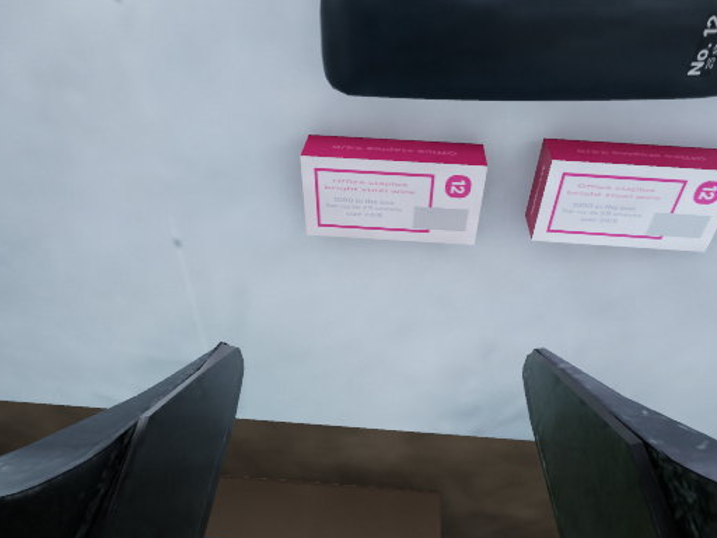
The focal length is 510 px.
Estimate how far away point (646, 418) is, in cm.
9.2
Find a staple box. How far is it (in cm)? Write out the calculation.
Position in the image: (681, 185)
Opposite edges: (632, 246), (638, 144)
Apparent span = √((638 - 632)² + (246 - 144)²) = 102 px
True span ≈ 3.9 cm
Distance from the camera = focal length · true span / apparent span = 510 · 3.9 / 102 = 19.5 cm
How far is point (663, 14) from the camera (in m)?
0.126
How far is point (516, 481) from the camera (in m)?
1.492
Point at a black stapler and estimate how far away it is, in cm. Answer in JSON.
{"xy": [367, 23], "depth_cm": 12.3}
